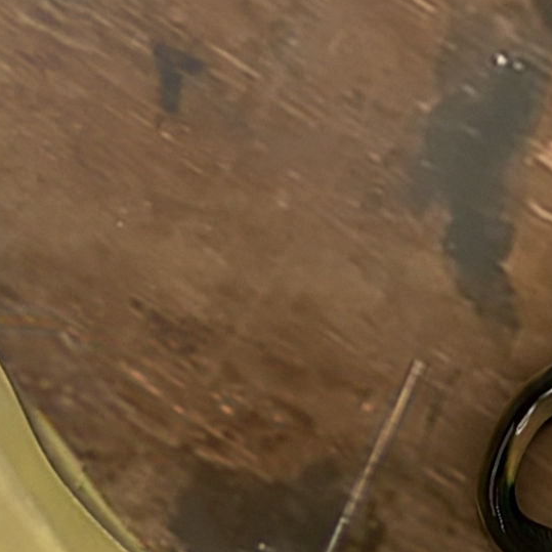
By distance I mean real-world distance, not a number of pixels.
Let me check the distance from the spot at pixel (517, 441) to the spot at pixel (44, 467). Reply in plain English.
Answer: Somewhere around 10.7 cm.
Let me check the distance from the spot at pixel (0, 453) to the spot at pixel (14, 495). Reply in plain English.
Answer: Somewhere around 1.0 cm.
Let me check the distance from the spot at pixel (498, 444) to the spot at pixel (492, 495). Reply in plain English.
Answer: Somewhere around 1.1 cm.
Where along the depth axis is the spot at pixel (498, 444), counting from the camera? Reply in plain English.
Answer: Looks like 18.8 cm.
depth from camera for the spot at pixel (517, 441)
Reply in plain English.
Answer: 18.5 cm, roughly.
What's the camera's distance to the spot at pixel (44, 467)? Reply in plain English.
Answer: The spot at pixel (44, 467) sits about 19.6 cm away.
